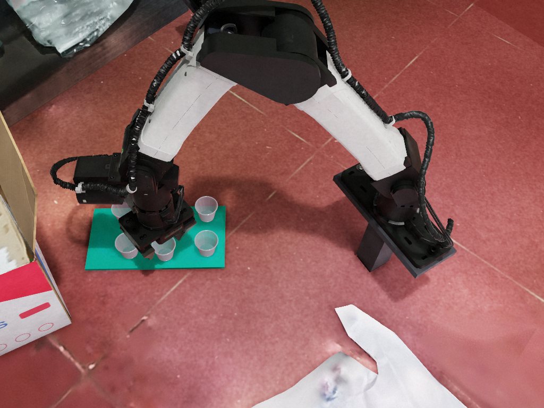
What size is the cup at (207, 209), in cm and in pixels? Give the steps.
Physical size ≈ 4.5 cm
Edge pixels: (201, 196), (212, 219)
Size in pixels = √((212 - 201)² + (219 - 196)²) = 25 px
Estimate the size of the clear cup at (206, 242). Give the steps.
Physical size ≈ 4.6 cm
Edge pixels: (206, 230), (206, 256)
Size in pixels = 256 - 230 = 26 px
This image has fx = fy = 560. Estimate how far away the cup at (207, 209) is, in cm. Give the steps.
Depth = focal length × physical size / size in pixels = 560 × 4.5 / 25 = 100.8 cm
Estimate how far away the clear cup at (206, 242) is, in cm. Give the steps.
Depth = focal length × physical size / size in pixels = 560 × 4.6 / 26 = 99.1 cm
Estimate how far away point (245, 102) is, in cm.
120.6
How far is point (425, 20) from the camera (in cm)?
140.7
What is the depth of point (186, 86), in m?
0.616
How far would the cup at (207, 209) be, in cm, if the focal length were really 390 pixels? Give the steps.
Depth = focal length × physical size / size in pixels = 390 × 4.5 / 25 = 70.2 cm
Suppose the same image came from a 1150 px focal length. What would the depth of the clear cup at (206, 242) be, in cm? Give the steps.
Depth = focal length × physical size / size in pixels = 1150 × 4.6 / 26 = 203.5 cm
